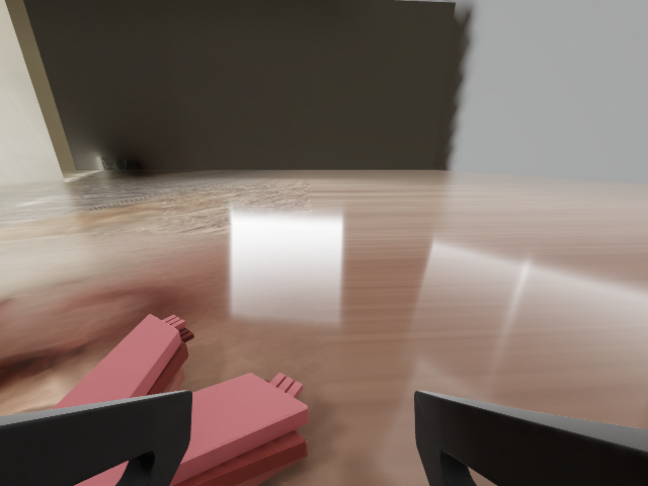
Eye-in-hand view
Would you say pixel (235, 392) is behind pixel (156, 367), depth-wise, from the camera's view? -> No.
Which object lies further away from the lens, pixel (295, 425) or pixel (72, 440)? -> Pixel (295, 425) is the farther one.
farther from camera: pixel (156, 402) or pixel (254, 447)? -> Pixel (254, 447) is deeper.
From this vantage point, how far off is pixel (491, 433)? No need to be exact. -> It's 4 centimetres away.
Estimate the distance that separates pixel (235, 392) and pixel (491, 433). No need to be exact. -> Somewhere around 13 centimetres.
